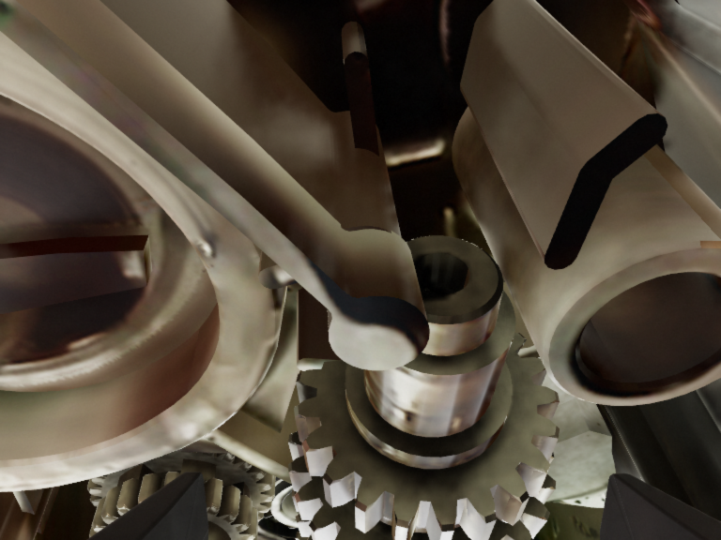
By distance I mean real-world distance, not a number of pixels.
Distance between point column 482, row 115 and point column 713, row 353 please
roughly 40 mm
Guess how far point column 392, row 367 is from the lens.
roughly 64 mm
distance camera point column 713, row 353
roughly 65 mm
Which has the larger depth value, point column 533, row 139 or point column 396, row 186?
point column 396, row 186
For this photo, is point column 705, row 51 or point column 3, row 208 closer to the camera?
point column 705, row 51
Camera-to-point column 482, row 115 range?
roughly 79 mm
